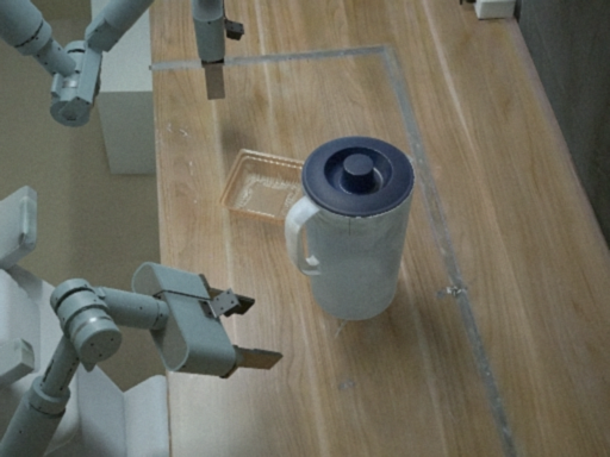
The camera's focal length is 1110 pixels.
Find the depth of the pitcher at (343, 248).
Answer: Approximately 1.58 metres
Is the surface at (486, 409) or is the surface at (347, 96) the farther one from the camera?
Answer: The surface at (347, 96)
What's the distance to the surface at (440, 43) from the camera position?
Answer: Approximately 2.18 metres
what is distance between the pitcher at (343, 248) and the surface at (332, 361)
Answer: Approximately 0.20 metres
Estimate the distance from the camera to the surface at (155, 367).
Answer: Approximately 2.73 metres
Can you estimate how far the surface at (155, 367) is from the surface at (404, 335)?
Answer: Approximately 1.15 metres
